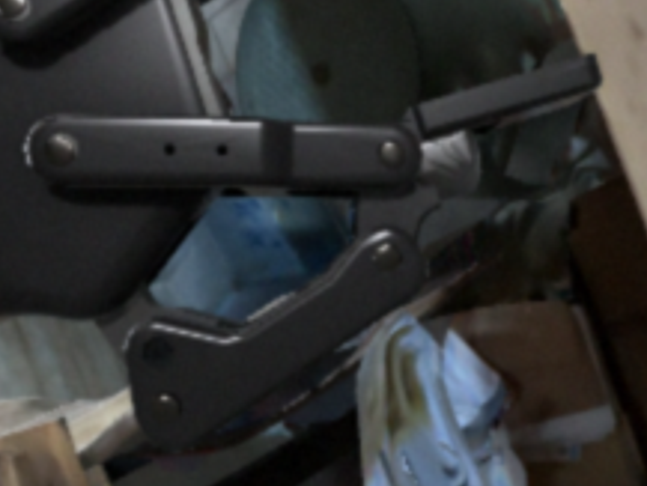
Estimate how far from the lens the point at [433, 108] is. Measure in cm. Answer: 14.7 cm
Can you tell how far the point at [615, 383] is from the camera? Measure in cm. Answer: 83.6 cm
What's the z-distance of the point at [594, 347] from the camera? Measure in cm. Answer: 85.8 cm
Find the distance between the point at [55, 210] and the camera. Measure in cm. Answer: 14.7 cm
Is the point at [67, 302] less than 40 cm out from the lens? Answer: yes
